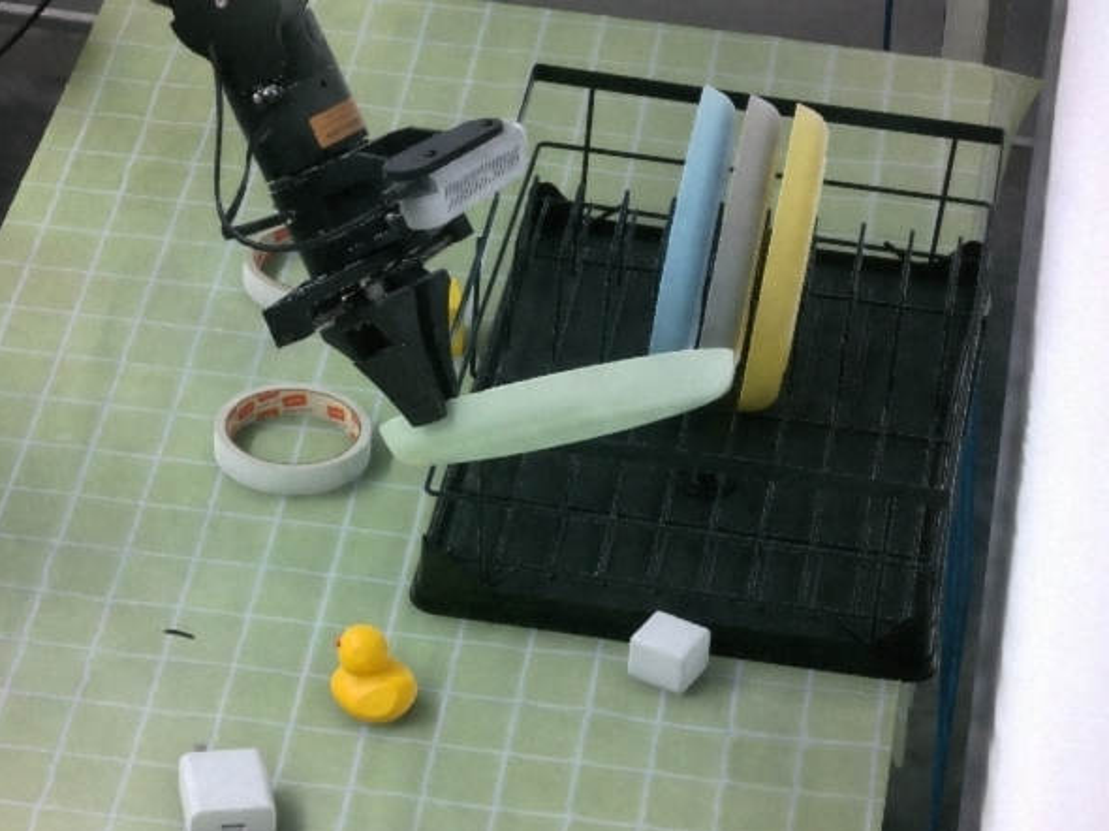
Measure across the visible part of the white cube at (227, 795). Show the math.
Physical span ≈ 4.7 cm
Edges: (182, 799), (272, 793)
Span in pixels = √((272 − 182)² + (799 − 793)²) = 90 px
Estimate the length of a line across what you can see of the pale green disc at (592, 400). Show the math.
Physical span ≈ 17.7 cm
Edges: (387, 447), (731, 370)
Span in pixels = √((731 − 387)² + (447 − 370)²) = 353 px
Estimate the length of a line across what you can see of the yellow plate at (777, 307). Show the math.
Physical span ≈ 17.5 cm
Edges: (758, 409), (815, 112)
Span in pixels = √((815 − 758)² + (409 − 112)²) = 302 px
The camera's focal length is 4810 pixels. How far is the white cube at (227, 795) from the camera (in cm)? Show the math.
Distance from the camera = focal length × physical span ÷ span in pixels = 4810 × 4.7 ÷ 90 = 251.2 cm
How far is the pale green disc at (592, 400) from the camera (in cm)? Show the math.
Distance from the camera = focal length × physical span ÷ span in pixels = 4810 × 17.7 ÷ 353 = 241.2 cm
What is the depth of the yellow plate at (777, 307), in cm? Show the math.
Distance from the camera = focal length × physical span ÷ span in pixels = 4810 × 17.5 ÷ 302 = 278.7 cm
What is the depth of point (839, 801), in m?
2.573
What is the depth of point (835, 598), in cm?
270.6
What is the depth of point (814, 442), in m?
2.832
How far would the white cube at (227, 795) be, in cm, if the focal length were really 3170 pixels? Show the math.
Distance from the camera = focal length × physical span ÷ span in pixels = 3170 × 4.7 ÷ 90 = 165.5 cm
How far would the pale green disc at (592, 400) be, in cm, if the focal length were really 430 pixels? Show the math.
Distance from the camera = focal length × physical span ÷ span in pixels = 430 × 17.7 ÷ 353 = 21.6 cm
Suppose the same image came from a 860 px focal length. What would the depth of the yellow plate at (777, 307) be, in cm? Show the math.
Distance from the camera = focal length × physical span ÷ span in pixels = 860 × 17.5 ÷ 302 = 49.8 cm
